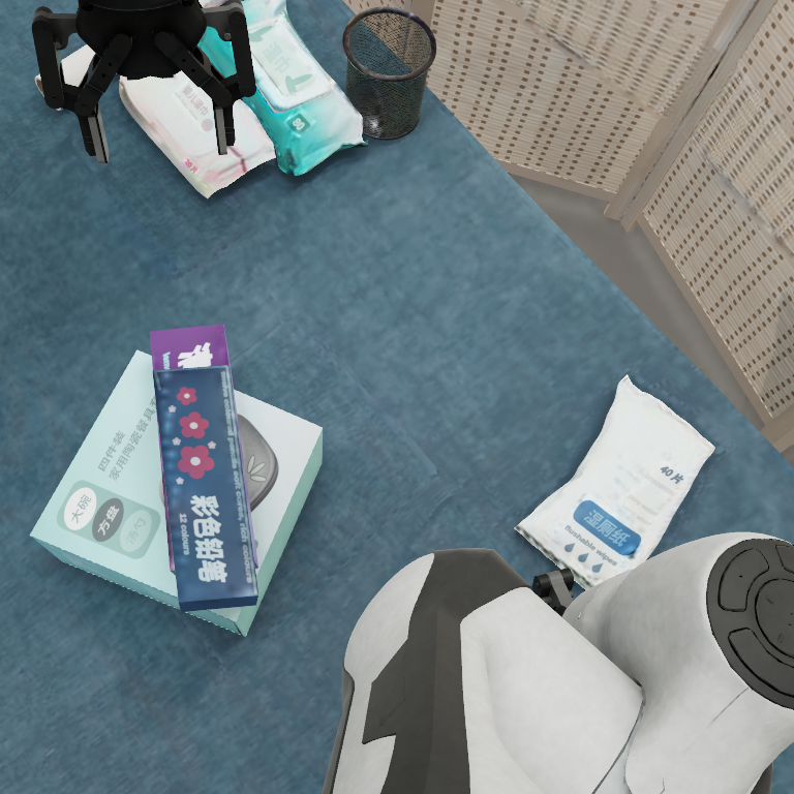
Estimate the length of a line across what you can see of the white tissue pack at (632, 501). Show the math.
Physical size ≈ 9.4 cm
Endpoints: (581, 464), (667, 527)
Size in the image = sqrt((667 - 581)^2 + (527 - 464)^2) = 107 px
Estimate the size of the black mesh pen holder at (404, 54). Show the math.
Physical size ≈ 12.8 cm
Endpoints: (389, 6), (389, 140)
Size in the image = 140 - 6 = 134 px
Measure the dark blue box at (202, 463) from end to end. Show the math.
Physical size ≈ 16.8 cm
Endpoints: (192, 368), (219, 608)
Size in the image = sqrt((219 - 192)^2 + (608 - 368)^2) = 242 px
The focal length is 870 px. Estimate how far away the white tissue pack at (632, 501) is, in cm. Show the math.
Distance = focal length * physical size / size in the image = 870 * 9.4 / 107 = 76.4 cm
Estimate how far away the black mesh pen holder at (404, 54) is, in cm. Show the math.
Distance = focal length * physical size / size in the image = 870 * 12.8 / 134 = 83.1 cm
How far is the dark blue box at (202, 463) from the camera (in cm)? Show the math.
Distance = focal length * physical size / size in the image = 870 * 16.8 / 242 = 60.4 cm
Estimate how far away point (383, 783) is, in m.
0.231
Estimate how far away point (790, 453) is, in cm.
166.5
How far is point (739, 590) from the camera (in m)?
0.343
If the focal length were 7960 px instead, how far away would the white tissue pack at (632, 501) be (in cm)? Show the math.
Distance = focal length * physical size / size in the image = 7960 * 9.4 / 107 = 699.3 cm
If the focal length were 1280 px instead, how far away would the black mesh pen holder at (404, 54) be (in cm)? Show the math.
Distance = focal length * physical size / size in the image = 1280 * 12.8 / 134 = 122.3 cm
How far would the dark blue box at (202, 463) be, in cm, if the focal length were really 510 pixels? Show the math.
Distance = focal length * physical size / size in the image = 510 * 16.8 / 242 = 35.4 cm
